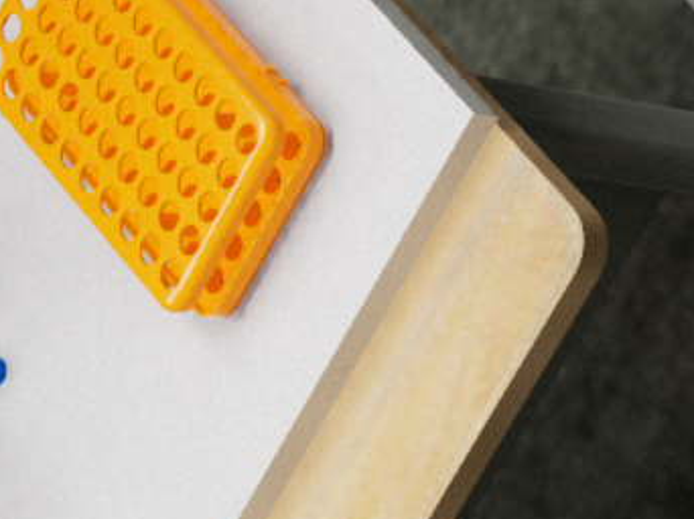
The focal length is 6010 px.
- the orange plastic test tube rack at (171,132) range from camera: 3.23 m
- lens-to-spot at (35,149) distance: 3.31 m
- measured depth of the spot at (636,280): 3.85 m
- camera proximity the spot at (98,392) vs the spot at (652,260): The spot at (98,392)
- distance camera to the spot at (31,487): 3.35 m
